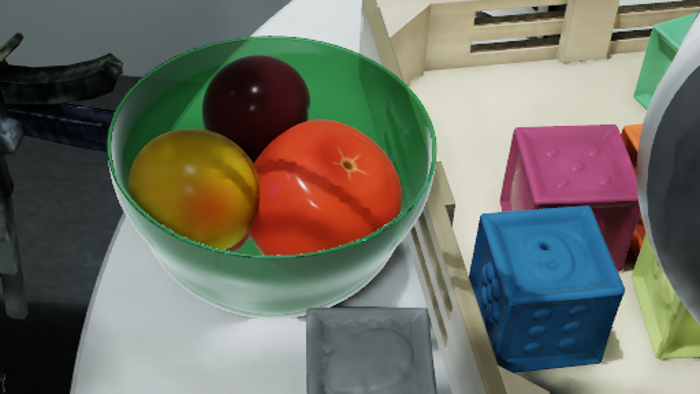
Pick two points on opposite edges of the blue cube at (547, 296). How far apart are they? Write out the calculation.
Real span: about 7.5 cm
Endpoints: (539, 209), (555, 367)
Span in pixels = sqrt((555 - 539)^2 + (367 - 209)^2) = 159 px
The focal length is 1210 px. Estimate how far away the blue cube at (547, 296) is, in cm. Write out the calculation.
Depth = focal length * real span / span in pixels = 1210 * 7.5 / 159 = 57.1 cm
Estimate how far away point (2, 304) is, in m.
1.529
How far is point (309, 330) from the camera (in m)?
0.525
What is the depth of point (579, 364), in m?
0.577
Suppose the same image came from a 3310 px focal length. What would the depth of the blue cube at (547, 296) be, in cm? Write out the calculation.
Depth = focal length * real span / span in pixels = 3310 * 7.5 / 159 = 156.1 cm
